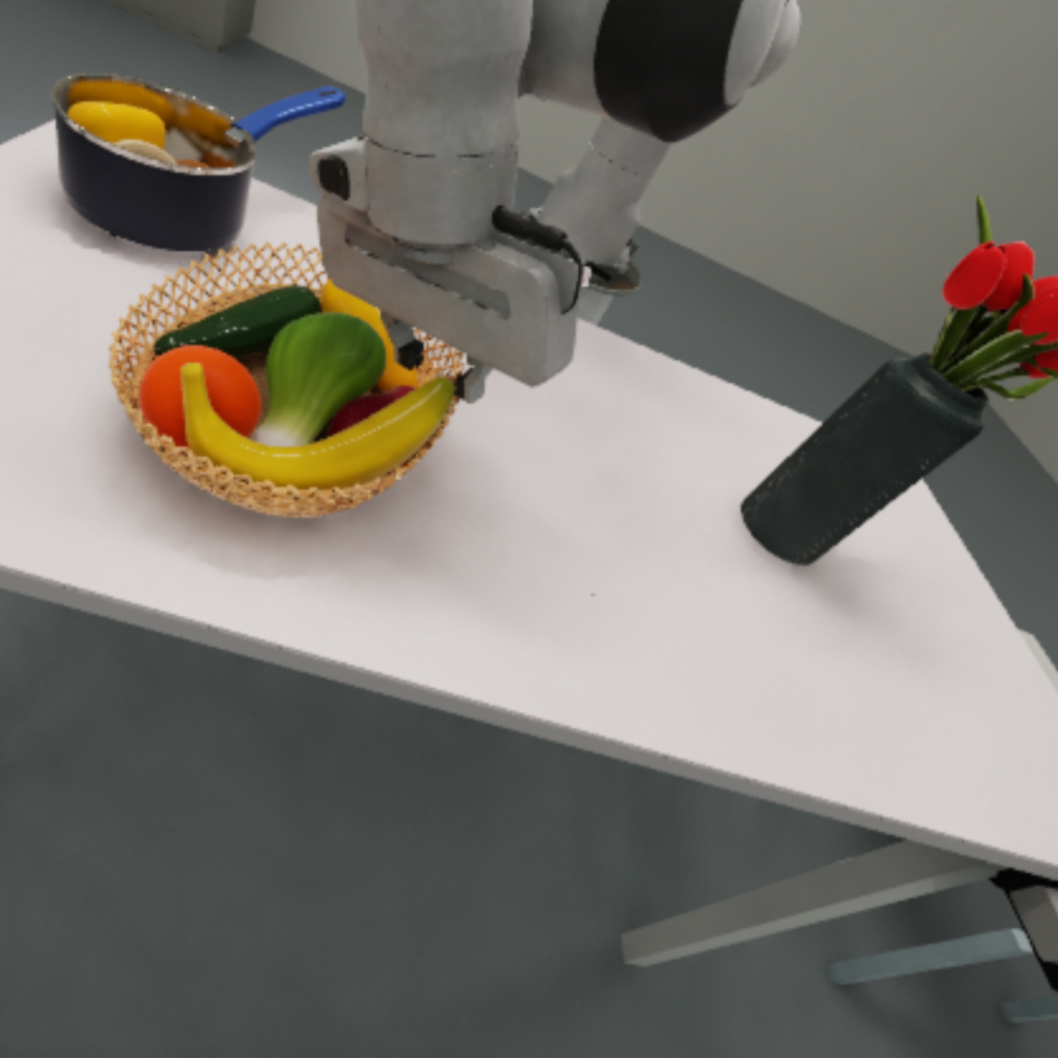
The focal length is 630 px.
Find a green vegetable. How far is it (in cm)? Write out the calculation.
Pixel: (320, 351)
Opposite edges: (264, 369), (367, 392)
Size in the image = sqrt((367 - 264)^2 + (392 - 369)^2) = 106 px
Physical size ≈ 8.2 cm
Distance = focal length * physical size / size in the image = 630 * 8.2 / 106 = 48.7 cm
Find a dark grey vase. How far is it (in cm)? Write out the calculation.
Pixel: (810, 501)
Opposite edges: (831, 416), (895, 498)
Size in the image = sqrt((895 - 831)^2 + (498 - 416)^2) = 104 px
Physical size ≈ 9.3 cm
Distance = focal length * physical size / size in the image = 630 * 9.3 / 104 = 56.3 cm
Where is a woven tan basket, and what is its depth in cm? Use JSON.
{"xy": [222, 488], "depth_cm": 40.0}
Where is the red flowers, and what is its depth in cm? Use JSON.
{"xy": [1044, 333], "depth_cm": 44.4}
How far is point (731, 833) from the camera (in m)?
1.30
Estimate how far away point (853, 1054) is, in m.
1.10
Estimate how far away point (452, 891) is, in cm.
103.4
